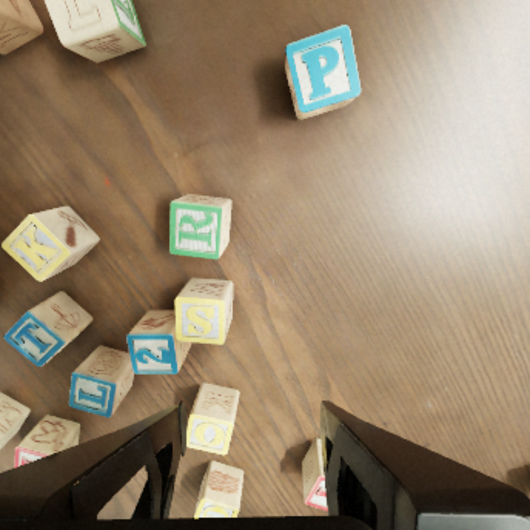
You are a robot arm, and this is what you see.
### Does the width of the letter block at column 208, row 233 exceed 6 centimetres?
no

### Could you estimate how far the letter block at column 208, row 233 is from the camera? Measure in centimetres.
16.8 centimetres

